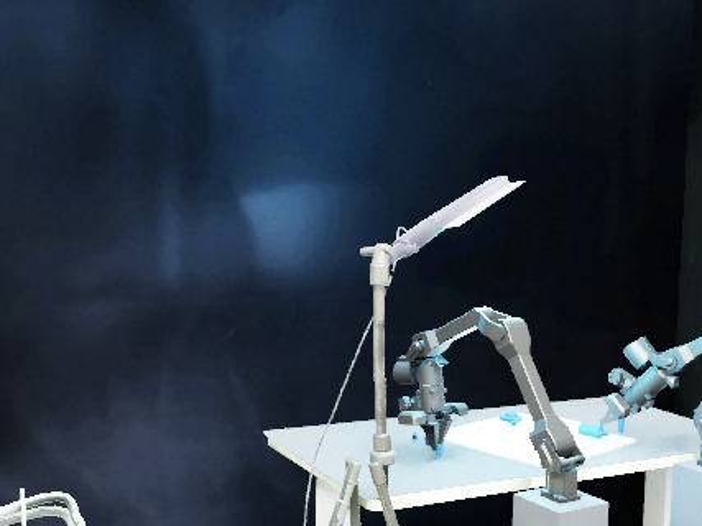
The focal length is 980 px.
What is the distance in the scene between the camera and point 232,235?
2831 mm

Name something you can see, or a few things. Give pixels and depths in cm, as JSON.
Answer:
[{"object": "light stand", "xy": [383, 255], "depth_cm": 199.0}]

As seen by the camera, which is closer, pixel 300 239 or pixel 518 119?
pixel 300 239

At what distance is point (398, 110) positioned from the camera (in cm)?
306.0

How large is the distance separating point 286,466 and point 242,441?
0.169 m

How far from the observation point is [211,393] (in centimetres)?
284.3

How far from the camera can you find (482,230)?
3.250 m

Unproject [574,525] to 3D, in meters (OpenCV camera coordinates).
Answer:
(0.458, 0.537, 2.001)

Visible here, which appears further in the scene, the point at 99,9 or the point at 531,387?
the point at 99,9

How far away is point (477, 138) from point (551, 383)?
91.4 centimetres

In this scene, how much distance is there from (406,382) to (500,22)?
141.0 cm

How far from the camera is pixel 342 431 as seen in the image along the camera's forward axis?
2.576 m

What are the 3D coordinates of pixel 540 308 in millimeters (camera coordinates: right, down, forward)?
(656, 157, 3393)

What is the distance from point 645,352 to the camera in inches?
95.60

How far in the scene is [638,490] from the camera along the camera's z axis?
3595 millimetres

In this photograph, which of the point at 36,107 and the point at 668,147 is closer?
the point at 36,107

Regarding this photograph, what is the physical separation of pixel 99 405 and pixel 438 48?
1.498m

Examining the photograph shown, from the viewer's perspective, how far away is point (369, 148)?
302.1 cm
